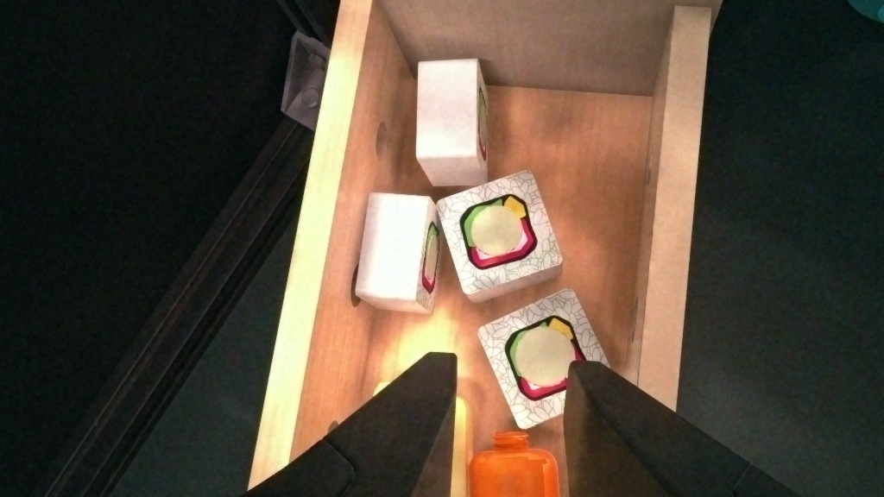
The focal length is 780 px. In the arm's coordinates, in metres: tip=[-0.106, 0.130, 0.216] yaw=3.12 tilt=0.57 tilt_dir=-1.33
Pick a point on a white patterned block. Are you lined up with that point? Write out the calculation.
White patterned block: pixel (533, 355)
Spot straight below the gripper: (546, 409)
Error right in the image ~ -0.005 m
Error up in the image ~ 0.018 m
Image right, in the arm's axes = (cos(yaw), sin(yaw)) = (cos(3.12), sin(3.12)) = (-1.000, 0.022)
Image up, in the arm's axes = (-sin(yaw), cos(yaw)) = (-0.022, -1.000)
Move = error right * image right + error up * image up = -0.005 * (-1.000, 0.022) + 0.018 * (-0.022, -1.000) = (0.005, -0.018) m
Target = tip + move = (-0.106, 0.130) + (0.005, -0.018) = (-0.101, 0.112) m
Length of the move = sqrt(0.005**2 + (-0.018)**2) = 0.019 m
Lined up (within 0.02 m)? 0.019 < 0.02, so yes
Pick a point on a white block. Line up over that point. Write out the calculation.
White block: pixel (397, 248)
Spot straight below the gripper: (546, 409)
Error right in the image ~ -0.051 m
Error up in the image ~ 0.050 m
Image right, in the arm's axes = (cos(yaw), sin(yaw)) = (cos(3.12), sin(3.12)) = (-1.000, 0.022)
Image up, in the arm's axes = (-sin(yaw), cos(yaw)) = (-0.022, -1.000)
Move = error right * image right + error up * image up = -0.051 * (-1.000, 0.022) + 0.050 * (-0.022, -1.000) = (0.050, -0.051) m
Target = tip + move = (-0.106, 0.130) + (0.050, -0.051) = (-0.056, 0.079) m
Length of the move = sqrt(0.050**2 + (-0.051)**2) = 0.071 m
Already lined up (within 0.02 m)? 0.071 >= 0.02, so no
